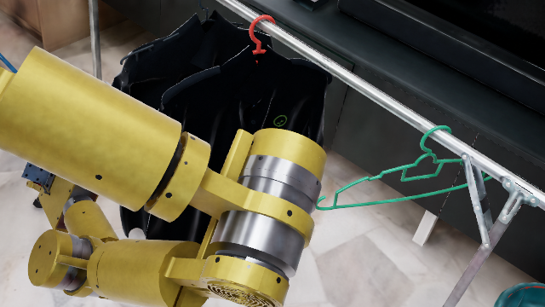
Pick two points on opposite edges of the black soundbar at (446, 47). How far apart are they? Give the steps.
True span ≈ 10.9 cm
Endpoints: (439, 63), (457, 27)
Apparent span = √((457 - 439)² + (63 - 27)²) = 40 px
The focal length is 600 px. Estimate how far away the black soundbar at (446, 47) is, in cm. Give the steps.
Depth = focal length × true span / apparent span = 600 × 10.9 / 40 = 163.5 cm
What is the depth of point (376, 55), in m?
1.662
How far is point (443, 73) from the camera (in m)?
1.645
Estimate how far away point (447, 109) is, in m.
1.524
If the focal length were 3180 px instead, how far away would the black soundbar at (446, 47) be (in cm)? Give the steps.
Depth = focal length × true span / apparent span = 3180 × 10.9 / 40 = 866.5 cm
